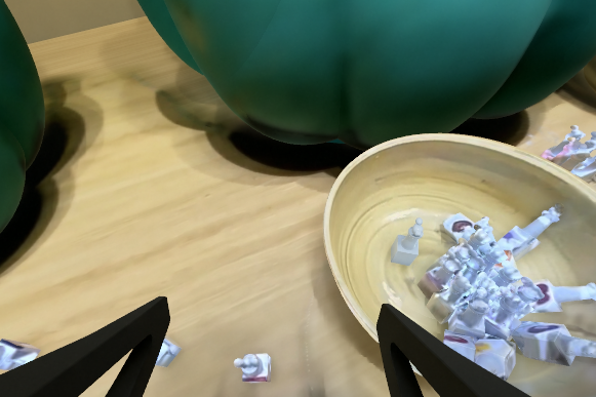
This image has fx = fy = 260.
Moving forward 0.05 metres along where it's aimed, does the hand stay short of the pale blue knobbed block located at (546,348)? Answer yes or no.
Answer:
Yes.
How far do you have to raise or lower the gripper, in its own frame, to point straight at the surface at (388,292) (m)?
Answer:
It's 0.133 metres down in the gripper's frame.
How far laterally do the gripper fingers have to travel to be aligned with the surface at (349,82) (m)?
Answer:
Approximately 0.069 metres to the right.
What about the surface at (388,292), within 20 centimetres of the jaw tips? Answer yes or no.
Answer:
No.
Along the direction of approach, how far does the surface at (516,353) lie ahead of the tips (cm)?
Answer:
Roughly 9.4 centimetres.
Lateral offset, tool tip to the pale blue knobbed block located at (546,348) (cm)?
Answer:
22.8 centimetres to the right, approximately.
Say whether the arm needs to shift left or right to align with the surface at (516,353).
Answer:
Should be right.
